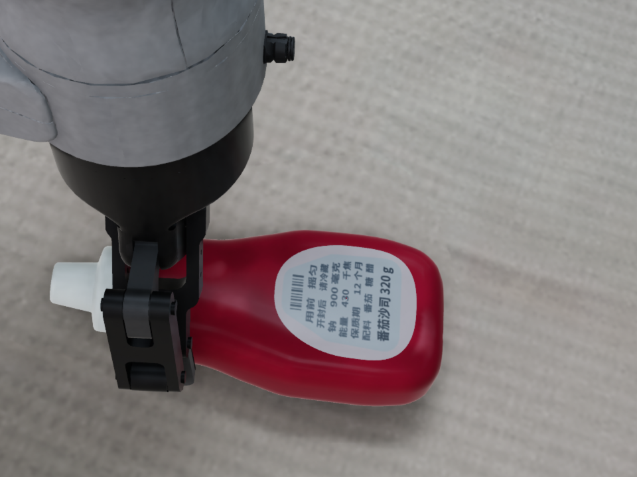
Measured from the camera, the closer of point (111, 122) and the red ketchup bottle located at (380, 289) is point (111, 122).
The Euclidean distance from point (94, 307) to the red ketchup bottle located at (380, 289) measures 12.8 centimeters.
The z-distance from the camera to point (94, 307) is 59.8 centimeters.
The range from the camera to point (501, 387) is 64.8 centimeters.
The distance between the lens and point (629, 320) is 67.7 centimeters.
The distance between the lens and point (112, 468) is 59.8 centimeters.
